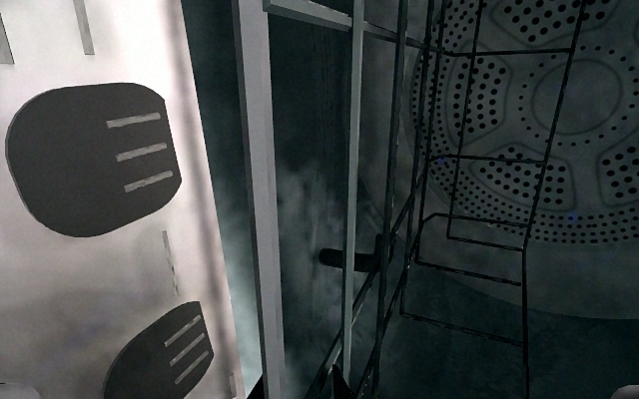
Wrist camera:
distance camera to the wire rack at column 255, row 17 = 52 millimetres
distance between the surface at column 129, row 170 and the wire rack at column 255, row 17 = 55 millimetres
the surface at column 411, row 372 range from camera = 372 millimetres
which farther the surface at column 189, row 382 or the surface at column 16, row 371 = The surface at column 189, row 382
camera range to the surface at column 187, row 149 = 100 millimetres
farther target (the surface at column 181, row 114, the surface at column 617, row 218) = The surface at column 617, row 218
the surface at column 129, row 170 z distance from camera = 86 millimetres
